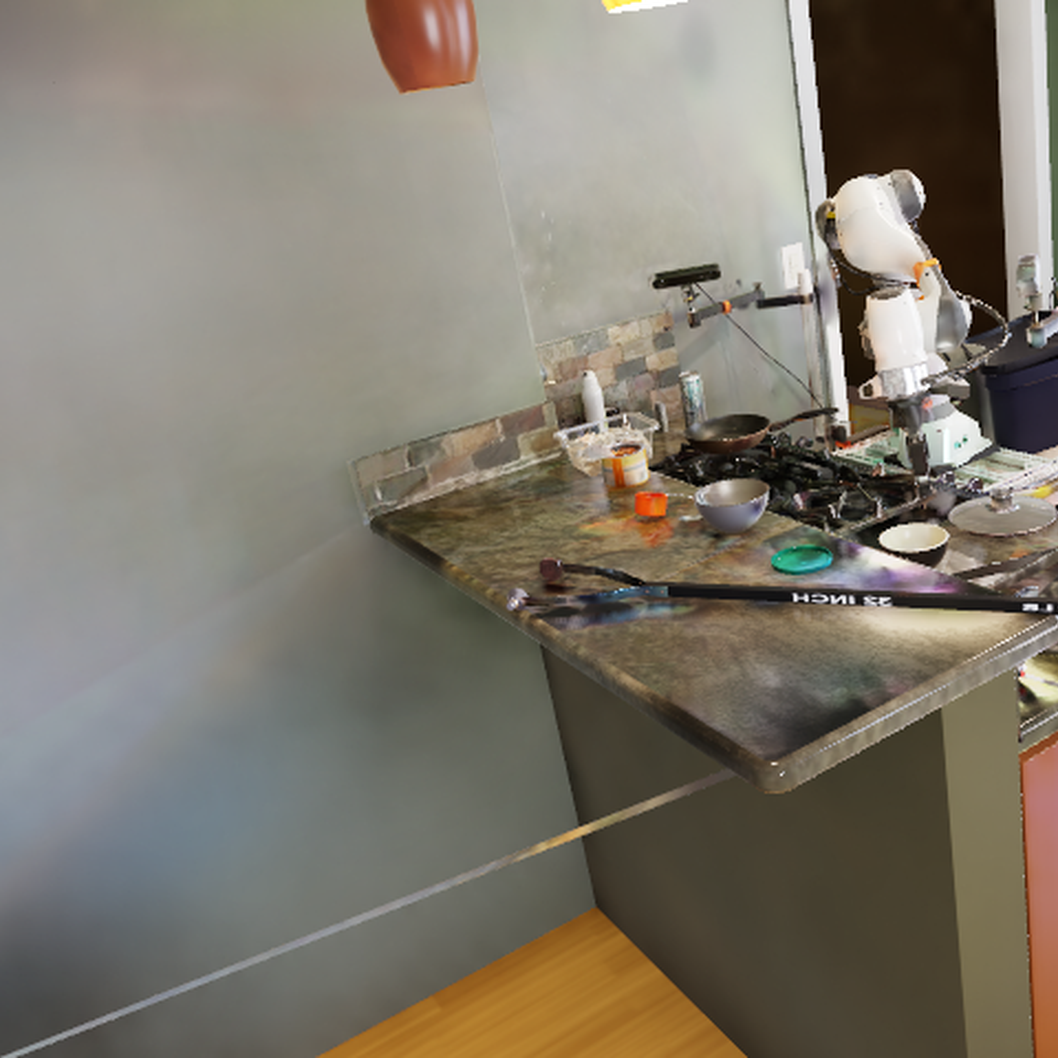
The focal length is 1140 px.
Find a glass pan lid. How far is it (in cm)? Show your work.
Location: (1023, 516)
Opposite edges: (950, 513), (1057, 513)
Apparent size = 1057 - 950 = 107 px
Physical size ~ 18.8 cm
Distance = focal length * physical size / apparent size = 1140 * 18.8 / 107 = 200.3 cm
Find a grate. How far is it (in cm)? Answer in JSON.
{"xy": [792, 505], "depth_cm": 226.6}
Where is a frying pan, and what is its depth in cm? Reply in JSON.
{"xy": [737, 428], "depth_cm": 267.8}
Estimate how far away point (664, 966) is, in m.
2.42
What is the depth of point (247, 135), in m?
1.90
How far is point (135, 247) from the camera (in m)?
1.85
